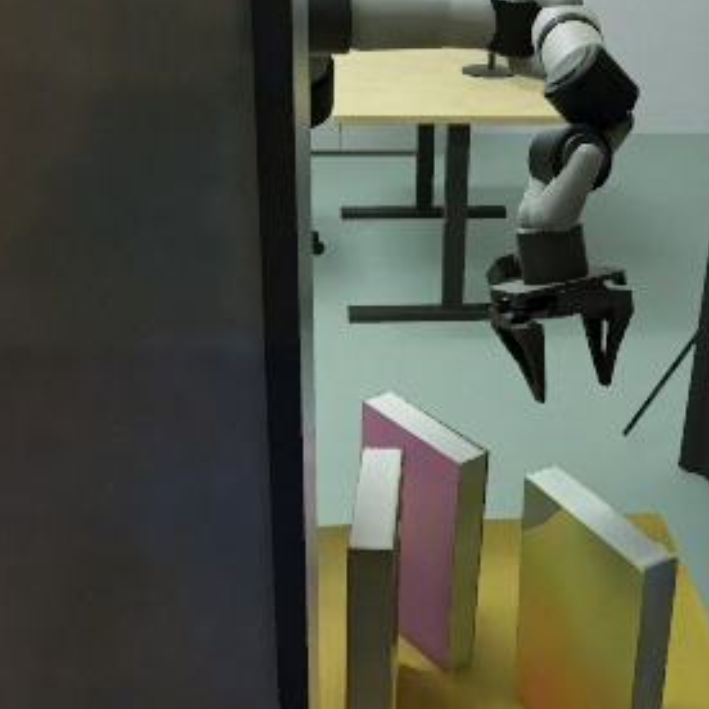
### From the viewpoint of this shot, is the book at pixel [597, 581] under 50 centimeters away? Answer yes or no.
no

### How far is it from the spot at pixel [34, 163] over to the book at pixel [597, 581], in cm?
69.4 centimeters

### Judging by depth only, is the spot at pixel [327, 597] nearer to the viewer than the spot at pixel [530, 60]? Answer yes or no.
no

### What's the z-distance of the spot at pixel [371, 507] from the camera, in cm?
100.9 centimeters

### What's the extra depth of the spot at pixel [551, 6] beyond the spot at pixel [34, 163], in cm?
63.4 centimeters

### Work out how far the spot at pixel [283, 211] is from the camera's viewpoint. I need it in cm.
45.2 centimeters

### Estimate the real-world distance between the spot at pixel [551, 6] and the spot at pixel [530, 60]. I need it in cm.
7.0 centimeters

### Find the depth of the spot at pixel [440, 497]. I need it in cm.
111.6 centimeters

